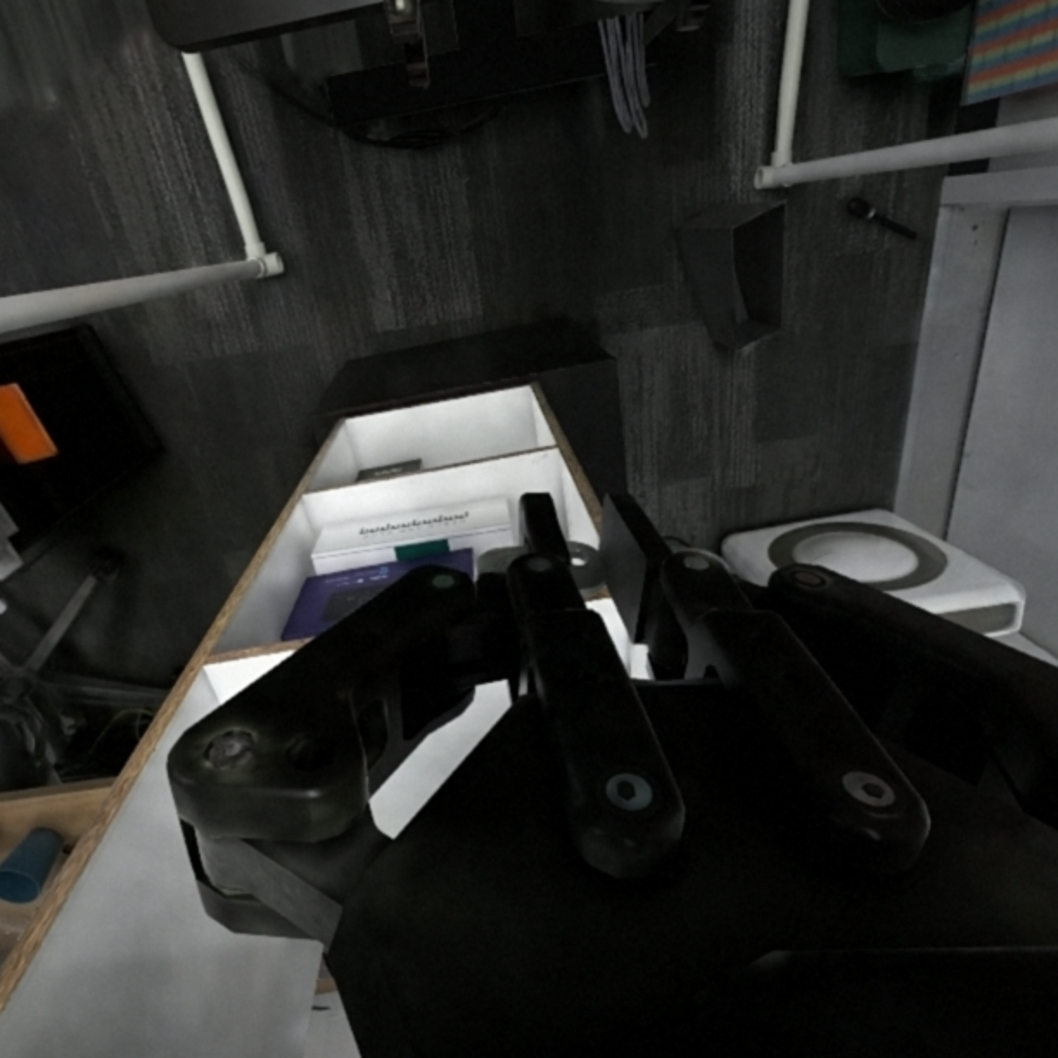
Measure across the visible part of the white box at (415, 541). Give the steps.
Real span ≈ 20.9 cm
Edges: (311, 558), (511, 526)
Span in pixels = √((511 - 311)² + (558 - 526)²) = 203 px
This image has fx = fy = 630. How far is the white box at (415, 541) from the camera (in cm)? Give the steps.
Depth = focal length × real span / span in pixels = 630 × 20.9 / 203 = 64.9 cm
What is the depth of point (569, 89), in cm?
121.1
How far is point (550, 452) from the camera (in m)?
0.682
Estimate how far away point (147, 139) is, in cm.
123.4
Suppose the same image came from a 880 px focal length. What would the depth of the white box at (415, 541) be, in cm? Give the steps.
Depth = focal length × real span / span in pixels = 880 × 20.9 / 203 = 90.6 cm
